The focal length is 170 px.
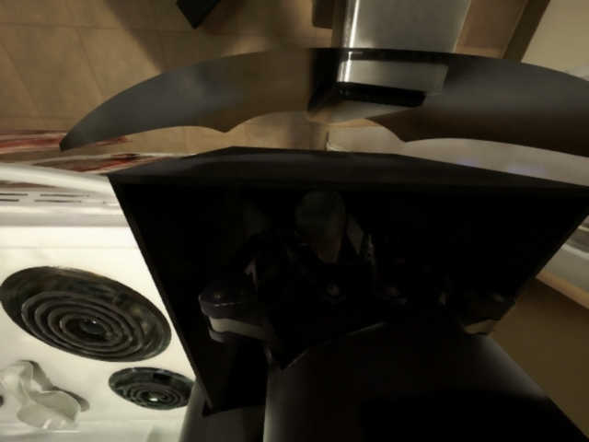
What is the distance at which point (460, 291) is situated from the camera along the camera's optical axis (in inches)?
3.13

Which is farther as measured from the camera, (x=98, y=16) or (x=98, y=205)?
(x=98, y=16)

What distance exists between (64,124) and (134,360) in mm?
1342

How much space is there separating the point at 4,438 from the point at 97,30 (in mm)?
1422

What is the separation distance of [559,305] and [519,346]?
0.144ft

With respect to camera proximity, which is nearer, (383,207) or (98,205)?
(383,207)

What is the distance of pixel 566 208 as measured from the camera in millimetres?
70

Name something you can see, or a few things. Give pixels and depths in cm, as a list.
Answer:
- stove coil [78,342]: 28.4 cm

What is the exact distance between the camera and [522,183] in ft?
0.216

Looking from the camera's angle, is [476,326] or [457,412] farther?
[476,326]

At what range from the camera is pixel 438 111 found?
0.109 m

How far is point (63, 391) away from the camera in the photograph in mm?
377

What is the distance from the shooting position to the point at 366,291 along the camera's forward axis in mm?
80

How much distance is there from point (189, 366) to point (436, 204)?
485 mm

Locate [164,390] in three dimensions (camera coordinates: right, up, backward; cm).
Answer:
(-27.4, -35.7, -36.3)

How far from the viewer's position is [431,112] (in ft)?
0.376

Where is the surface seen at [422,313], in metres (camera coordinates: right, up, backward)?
(0.053, -0.038, -0.071)

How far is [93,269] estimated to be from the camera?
9.00 inches
